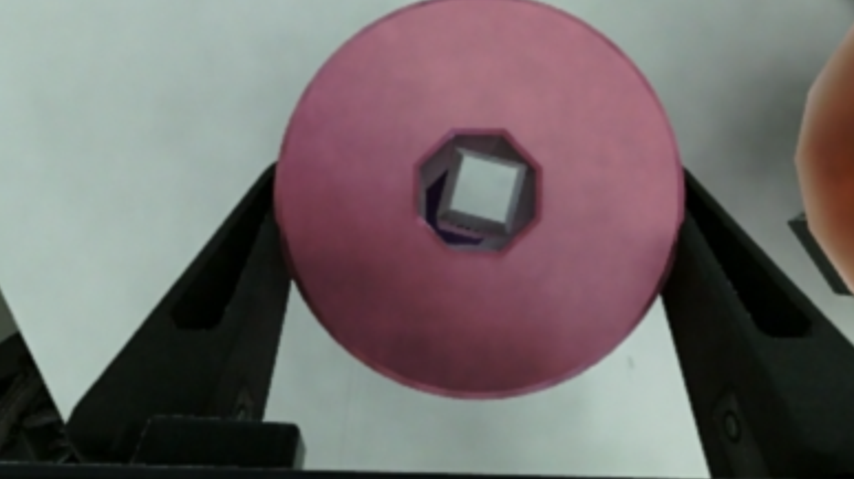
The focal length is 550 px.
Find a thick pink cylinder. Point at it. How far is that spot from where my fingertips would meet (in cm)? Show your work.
Where the fingertips would meet: pixel (470, 171), depth ≈ 12.6 cm
Thick pink cylinder: pixel (484, 87), depth ≈ 10.1 cm
Forward = object depth - fingertip depth = 10.1 - 12.6 = -2.5 cm
Right of the fingertips ≈ 0.0 cm
Down from the fingertips ≈ -1.4 cm
Straight-line distance = √(forward² + right² + down²) = √((-2.5)² + 0.0² + (-1.4)²) = 2.9 cm
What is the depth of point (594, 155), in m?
0.100
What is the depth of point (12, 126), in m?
0.215
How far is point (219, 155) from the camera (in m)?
0.211
